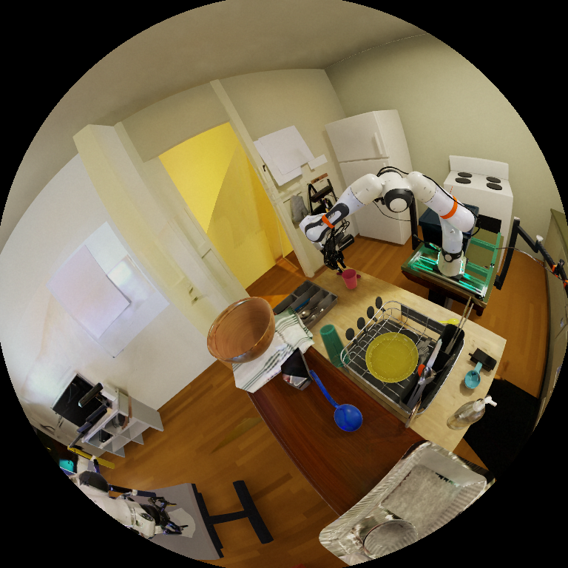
From where this photo was taken, how far away is the blue ladle at (345, 413) (cm)? A rough figure will do. Digits only.
=> 40
Tell me the distance between the clear pump bottle at (462, 418) and the grey cutlery tray at (329, 297). In cm, please. A rough figure will do. Digits only.
=> 78
Give me the range from the camera to the wooden bowl at (239, 322). In cm, please. A rough figure will do. Digits only.
=> 82
